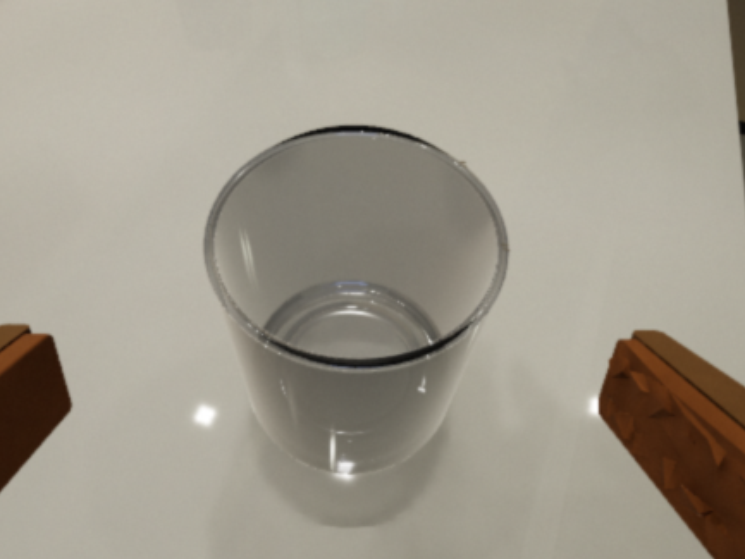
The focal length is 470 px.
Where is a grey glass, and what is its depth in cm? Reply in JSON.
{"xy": [343, 375], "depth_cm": 9.4}
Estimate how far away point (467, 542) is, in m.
0.16
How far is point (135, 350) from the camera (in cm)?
19.0
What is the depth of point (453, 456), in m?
0.17
